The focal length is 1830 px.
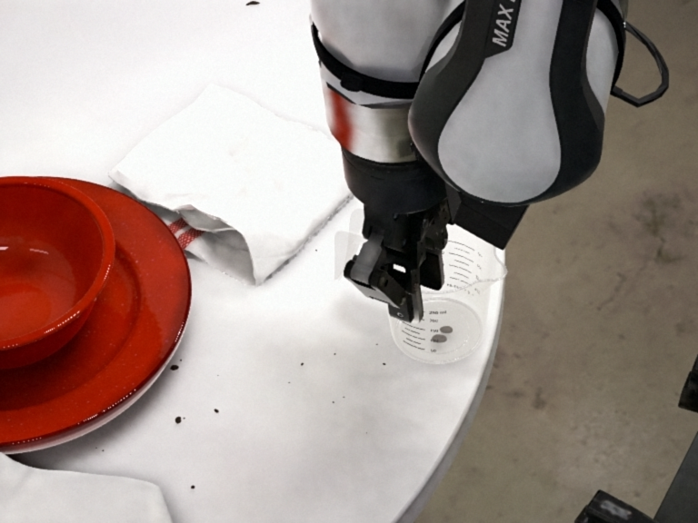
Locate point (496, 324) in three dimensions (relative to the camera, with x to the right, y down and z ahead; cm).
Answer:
(10.7, 4.6, 132.0)

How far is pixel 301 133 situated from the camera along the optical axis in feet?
4.78

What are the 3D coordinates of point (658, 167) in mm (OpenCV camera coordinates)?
(418, -127, 2468)

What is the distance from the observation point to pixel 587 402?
2200 mm

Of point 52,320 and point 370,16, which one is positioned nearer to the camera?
point 370,16

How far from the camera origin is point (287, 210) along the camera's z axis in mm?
1380

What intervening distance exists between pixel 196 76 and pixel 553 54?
686mm

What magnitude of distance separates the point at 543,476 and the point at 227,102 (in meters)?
0.83

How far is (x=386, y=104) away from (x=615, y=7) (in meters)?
0.15

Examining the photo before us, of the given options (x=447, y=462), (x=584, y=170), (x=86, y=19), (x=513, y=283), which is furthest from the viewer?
(x=513, y=283)

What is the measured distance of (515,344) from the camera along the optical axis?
7.444ft

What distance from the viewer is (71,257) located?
1.34 metres

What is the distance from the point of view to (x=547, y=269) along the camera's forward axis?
2352mm

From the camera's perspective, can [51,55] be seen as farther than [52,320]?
Yes

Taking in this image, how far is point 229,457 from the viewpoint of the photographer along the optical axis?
1.25 meters

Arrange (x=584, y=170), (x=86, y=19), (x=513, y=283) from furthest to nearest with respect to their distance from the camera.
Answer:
(x=513, y=283) > (x=86, y=19) > (x=584, y=170)

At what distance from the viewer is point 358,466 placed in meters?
1.24

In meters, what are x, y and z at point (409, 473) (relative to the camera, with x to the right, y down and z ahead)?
(0.041, 0.143, 1.232)

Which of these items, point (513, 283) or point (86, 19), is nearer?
point (86, 19)

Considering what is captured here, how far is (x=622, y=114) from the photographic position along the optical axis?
8.344 ft

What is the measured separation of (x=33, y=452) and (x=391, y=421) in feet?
0.81

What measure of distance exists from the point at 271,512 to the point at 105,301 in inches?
8.69

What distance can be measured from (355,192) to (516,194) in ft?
0.65
